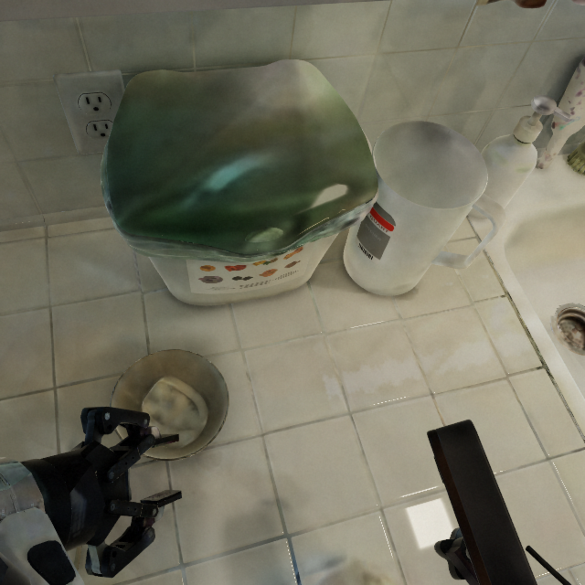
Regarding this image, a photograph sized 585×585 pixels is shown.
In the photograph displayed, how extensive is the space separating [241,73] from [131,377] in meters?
0.357

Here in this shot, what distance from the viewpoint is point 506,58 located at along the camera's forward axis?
0.703 m

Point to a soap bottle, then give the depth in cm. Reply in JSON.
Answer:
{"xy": [504, 171], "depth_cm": 73.4}

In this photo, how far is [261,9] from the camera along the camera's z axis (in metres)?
0.550

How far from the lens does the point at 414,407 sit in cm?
66.0

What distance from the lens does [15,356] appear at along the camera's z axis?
24.99 inches

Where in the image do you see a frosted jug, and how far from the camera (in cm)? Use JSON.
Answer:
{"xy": [441, 191], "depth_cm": 68.5}

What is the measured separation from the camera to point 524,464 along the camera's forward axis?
2.099ft

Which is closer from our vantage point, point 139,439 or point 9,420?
point 139,439

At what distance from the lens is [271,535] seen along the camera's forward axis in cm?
56.9

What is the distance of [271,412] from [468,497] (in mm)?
328

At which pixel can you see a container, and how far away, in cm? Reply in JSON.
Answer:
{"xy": [164, 251], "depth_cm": 53.3}

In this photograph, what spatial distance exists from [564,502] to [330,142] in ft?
1.648

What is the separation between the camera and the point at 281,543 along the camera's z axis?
56.6 centimetres

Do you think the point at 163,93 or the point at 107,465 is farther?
the point at 163,93

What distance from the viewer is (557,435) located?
0.663m

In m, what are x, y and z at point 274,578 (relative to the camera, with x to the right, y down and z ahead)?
(-0.019, 0.300, 0.549)

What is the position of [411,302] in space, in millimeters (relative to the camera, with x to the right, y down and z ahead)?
(168, 14, 736)

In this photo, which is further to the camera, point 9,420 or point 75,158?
point 75,158

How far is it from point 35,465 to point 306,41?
50.9 cm
